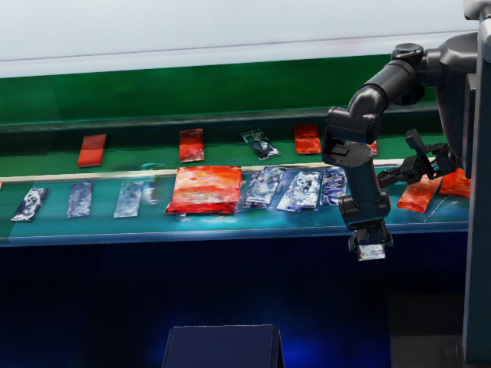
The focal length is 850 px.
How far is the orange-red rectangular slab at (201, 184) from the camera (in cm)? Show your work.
Real size ≈ 22.4 cm
Edge pixels: (175, 186), (240, 183)
Size in pixels = √((240 - 175)² + (186 - 183)²) = 65 px
Distance = focal length × real size / size in pixels = 850 × 22.4 / 65 = 292.9 cm
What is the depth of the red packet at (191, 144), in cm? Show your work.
Real size ≈ 8.7 cm
Edge pixels: (179, 146), (203, 144)
Size in pixels = √((203 - 179)² + (146 - 144)²) = 24 px
Distance = focal length × real size / size in pixels = 850 × 8.7 / 24 = 308.1 cm
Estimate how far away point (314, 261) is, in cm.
359.9
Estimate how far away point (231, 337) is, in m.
2.676
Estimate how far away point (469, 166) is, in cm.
222.8
